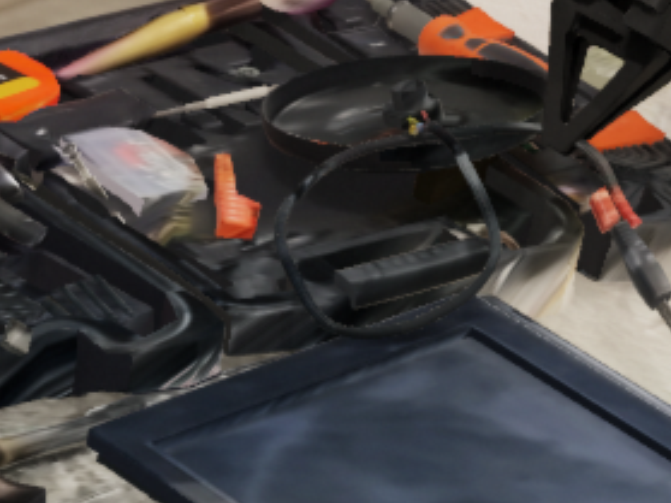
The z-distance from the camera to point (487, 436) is 348 cm.
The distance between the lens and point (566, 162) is 378 cm.
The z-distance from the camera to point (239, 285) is 362 cm.
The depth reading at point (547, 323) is 369 cm.
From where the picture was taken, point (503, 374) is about 353 cm away.
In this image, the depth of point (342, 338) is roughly 353 cm.
